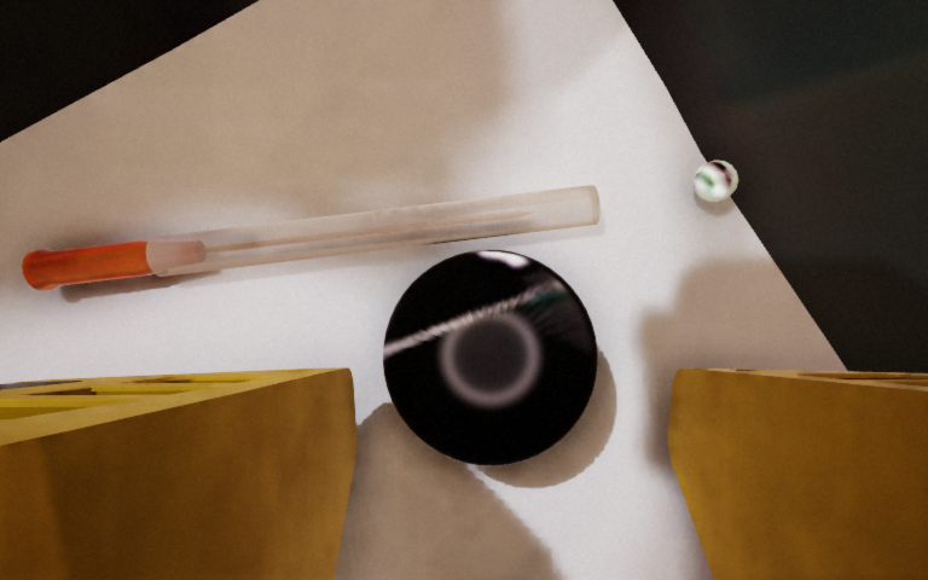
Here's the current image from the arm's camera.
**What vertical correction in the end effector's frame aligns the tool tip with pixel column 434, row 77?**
Go 50 millimetres up.

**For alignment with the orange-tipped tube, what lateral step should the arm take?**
Something like 75 millimetres to the left.

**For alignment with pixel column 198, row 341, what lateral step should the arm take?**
Something like 55 millimetres to the left.

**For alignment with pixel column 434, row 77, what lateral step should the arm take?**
Something like 13 millimetres to the left.

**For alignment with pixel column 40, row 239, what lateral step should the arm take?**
Something like 85 millimetres to the left.

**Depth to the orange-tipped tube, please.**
The camera is 86 millimetres from the orange-tipped tube.

